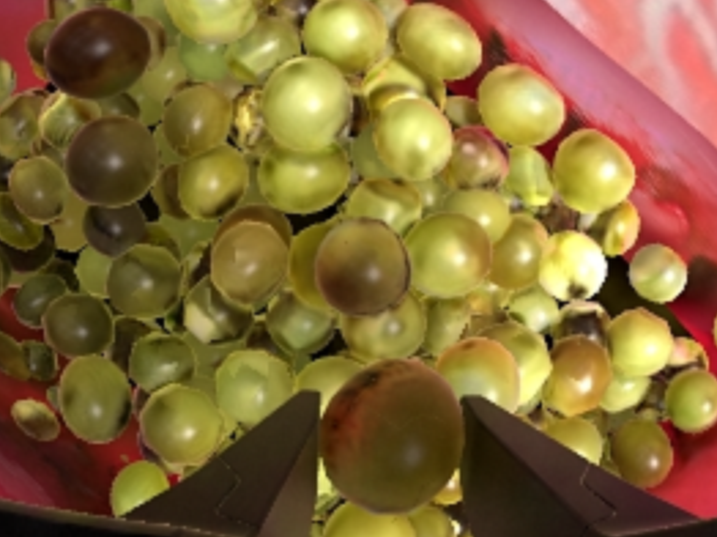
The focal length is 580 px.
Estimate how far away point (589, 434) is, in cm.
22.1
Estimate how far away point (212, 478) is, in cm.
6.7
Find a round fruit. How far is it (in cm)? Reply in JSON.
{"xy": [392, 434], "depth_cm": 9.0}
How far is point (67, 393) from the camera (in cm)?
18.5
